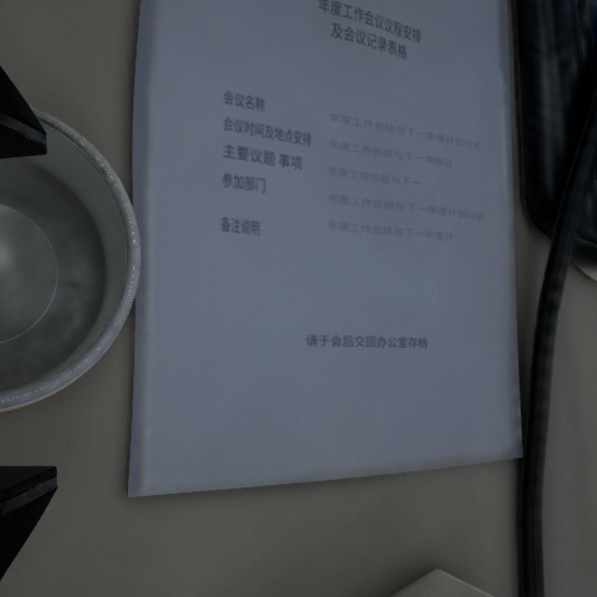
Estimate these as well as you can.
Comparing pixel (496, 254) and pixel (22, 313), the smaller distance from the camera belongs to pixel (22, 313).
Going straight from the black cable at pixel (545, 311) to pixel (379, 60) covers 15.9 cm.
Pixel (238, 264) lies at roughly 28.4 cm from the camera.
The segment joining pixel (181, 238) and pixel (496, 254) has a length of 17.7 cm.
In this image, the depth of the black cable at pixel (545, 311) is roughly 34.3 cm.
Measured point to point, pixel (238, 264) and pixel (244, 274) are 0.6 cm apart.
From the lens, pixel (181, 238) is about 27.2 cm away.
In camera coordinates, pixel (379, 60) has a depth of 32.0 cm.
